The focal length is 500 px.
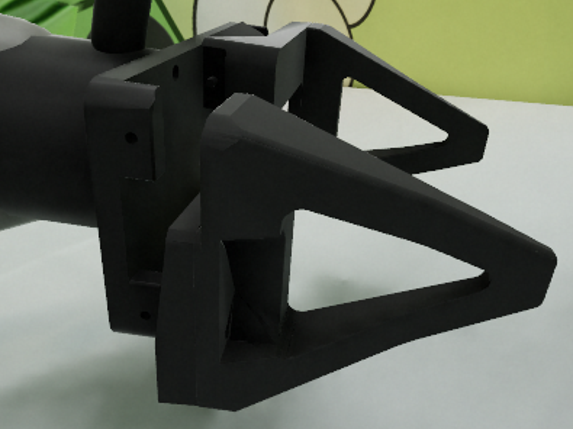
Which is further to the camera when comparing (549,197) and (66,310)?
(549,197)

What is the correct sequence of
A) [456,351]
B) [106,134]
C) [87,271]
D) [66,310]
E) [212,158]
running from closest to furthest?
[212,158], [106,134], [456,351], [66,310], [87,271]

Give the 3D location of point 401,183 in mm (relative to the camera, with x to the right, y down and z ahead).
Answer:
(23, -6, 96)

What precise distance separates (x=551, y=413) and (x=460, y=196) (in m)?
0.173

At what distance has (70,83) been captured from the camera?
0.454 ft

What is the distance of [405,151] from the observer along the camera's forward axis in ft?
0.640

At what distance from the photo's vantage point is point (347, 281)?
236 millimetres

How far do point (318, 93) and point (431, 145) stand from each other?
0.049 metres

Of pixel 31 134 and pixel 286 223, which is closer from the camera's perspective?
pixel 286 223

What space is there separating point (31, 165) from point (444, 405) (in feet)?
0.464

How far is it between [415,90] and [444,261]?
9.6 centimetres

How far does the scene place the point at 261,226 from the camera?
3.61 inches

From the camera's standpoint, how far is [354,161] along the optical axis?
9.4 centimetres

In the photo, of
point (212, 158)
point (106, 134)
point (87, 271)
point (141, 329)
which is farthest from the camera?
point (87, 271)

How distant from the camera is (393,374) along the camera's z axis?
0.178 metres

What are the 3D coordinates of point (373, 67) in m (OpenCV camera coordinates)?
(0.033, -0.055, 0.182)

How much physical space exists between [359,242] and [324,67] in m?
0.111

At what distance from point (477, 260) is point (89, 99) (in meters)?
0.085

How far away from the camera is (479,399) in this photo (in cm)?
16.1

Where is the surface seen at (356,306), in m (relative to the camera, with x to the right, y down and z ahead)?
(0.017, 0.022, 0.117)

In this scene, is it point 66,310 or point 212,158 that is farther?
point 66,310

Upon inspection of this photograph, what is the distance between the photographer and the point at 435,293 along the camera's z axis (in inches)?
4.37

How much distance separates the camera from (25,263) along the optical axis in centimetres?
30.4
